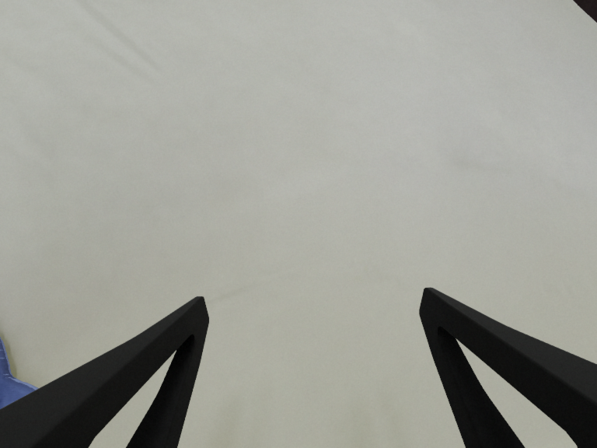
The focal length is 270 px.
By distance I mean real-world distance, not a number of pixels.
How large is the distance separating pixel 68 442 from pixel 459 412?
10.2 cm

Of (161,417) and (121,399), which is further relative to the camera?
(161,417)

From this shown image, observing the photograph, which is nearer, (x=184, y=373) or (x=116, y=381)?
(x=116, y=381)

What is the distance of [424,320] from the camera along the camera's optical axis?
0.11m

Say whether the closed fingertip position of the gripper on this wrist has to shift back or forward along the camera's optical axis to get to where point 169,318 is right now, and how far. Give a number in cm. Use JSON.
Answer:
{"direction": "back", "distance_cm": 2.2}

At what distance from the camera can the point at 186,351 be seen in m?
0.10

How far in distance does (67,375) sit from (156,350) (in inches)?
0.78

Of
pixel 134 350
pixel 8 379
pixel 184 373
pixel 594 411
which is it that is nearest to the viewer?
pixel 594 411

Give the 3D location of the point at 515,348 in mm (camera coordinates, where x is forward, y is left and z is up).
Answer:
(62, -50, -29)

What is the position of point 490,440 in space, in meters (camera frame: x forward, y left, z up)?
(0.077, -0.055, -0.062)

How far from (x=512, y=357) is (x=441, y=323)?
3.0 centimetres

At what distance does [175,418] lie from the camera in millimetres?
87

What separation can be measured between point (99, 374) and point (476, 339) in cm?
9.6

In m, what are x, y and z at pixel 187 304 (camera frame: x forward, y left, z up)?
(0.101, 0.042, -0.030)

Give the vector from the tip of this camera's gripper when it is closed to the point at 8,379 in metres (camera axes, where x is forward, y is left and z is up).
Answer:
(0.084, 0.217, -0.080)

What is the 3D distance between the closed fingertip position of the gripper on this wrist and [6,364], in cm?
25.2

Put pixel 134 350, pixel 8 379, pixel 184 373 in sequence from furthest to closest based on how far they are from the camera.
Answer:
pixel 8 379 → pixel 184 373 → pixel 134 350

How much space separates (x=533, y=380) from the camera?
0.06 meters

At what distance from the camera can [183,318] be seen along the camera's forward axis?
0.301ft

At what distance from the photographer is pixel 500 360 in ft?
0.22

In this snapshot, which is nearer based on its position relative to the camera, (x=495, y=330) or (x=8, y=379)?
(x=495, y=330)

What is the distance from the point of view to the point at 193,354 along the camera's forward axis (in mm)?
100

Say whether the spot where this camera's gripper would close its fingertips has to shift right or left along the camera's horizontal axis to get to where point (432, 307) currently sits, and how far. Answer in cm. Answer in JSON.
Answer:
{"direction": "right", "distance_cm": 4.4}

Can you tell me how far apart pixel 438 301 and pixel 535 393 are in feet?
0.12

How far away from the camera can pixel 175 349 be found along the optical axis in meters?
0.09

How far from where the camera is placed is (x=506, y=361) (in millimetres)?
65
